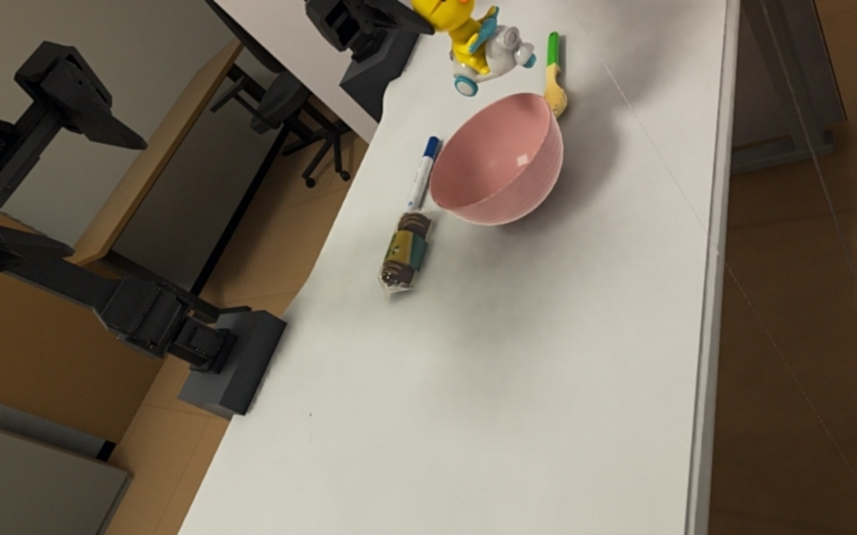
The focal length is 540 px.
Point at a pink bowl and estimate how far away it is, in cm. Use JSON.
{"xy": [500, 160], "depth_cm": 61.3}
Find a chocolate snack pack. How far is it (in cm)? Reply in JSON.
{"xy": [413, 231], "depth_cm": 64.3}
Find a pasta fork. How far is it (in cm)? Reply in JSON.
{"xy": [559, 101], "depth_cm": 62.7}
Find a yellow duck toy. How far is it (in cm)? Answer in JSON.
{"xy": [478, 44], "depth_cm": 47.9}
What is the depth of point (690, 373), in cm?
36.6
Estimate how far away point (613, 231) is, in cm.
47.5
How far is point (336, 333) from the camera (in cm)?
68.3
